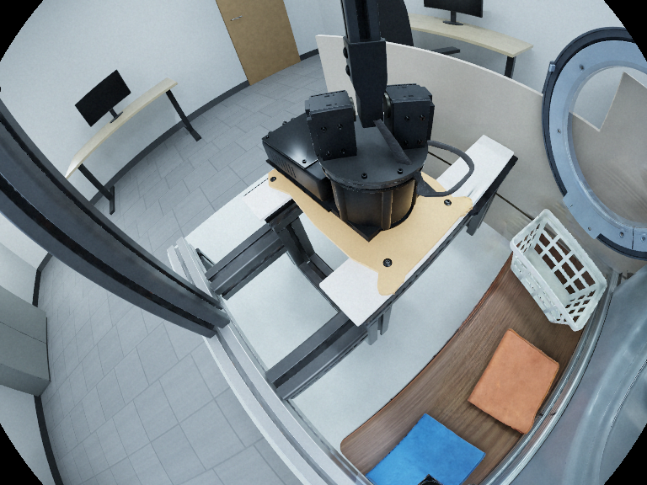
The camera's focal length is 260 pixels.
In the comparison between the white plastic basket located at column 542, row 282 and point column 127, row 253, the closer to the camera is point column 127, row 253.
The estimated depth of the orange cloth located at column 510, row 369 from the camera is 22.2 centimetres.
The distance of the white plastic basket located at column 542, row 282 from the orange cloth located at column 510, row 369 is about 11.0 centimetres.
